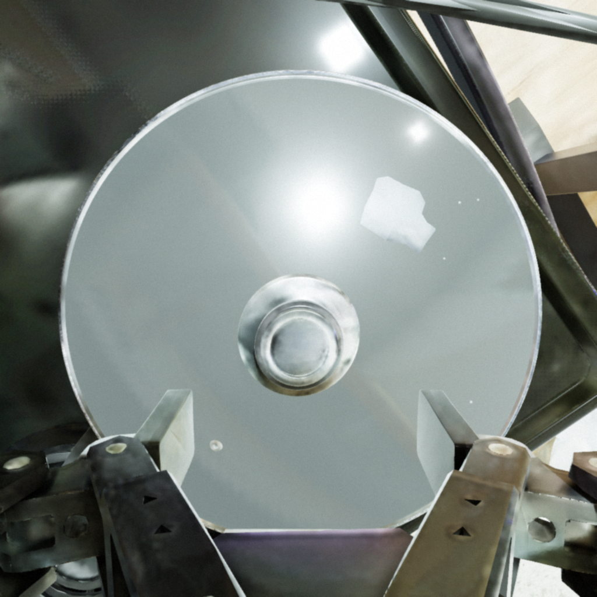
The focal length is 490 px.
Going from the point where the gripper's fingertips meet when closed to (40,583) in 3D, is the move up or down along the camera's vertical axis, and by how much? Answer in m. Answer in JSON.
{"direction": "down", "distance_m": 0.021}

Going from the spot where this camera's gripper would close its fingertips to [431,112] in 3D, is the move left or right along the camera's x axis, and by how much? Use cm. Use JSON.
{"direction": "right", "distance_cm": 6.7}

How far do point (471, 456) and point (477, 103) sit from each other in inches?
14.22

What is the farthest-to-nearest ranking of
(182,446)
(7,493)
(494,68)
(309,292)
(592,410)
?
(494,68)
(592,410)
(309,292)
(182,446)
(7,493)

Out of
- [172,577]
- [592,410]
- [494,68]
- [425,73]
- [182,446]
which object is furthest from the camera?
[494,68]

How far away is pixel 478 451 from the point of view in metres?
0.104

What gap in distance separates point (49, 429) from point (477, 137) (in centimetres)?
36.3

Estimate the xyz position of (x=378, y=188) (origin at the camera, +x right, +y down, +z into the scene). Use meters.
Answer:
(0.040, -0.055, 0.244)

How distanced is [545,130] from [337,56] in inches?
42.38

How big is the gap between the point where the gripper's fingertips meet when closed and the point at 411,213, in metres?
0.130

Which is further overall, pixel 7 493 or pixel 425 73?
pixel 425 73

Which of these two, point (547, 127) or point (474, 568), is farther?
point (547, 127)

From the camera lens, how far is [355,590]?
0.069m

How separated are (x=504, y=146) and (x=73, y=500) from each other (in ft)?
1.300

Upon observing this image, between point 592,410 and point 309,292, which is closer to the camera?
point 309,292

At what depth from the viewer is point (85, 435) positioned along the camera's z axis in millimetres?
288

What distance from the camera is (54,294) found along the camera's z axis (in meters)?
0.348

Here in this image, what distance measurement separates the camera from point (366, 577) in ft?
0.236

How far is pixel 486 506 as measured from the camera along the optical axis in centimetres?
7.8

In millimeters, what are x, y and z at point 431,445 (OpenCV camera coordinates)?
(36, 40, 134)

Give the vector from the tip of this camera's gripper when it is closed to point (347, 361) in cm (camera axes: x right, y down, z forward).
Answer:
(2.3, -0.4, 9.0)

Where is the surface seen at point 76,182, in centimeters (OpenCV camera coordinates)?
(-15.2, -7.9, 33.5)

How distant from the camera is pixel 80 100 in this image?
0.326 m

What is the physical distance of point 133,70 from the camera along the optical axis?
323mm

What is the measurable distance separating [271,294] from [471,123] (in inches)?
7.18

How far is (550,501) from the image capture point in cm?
9.8

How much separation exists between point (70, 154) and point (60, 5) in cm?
9.3
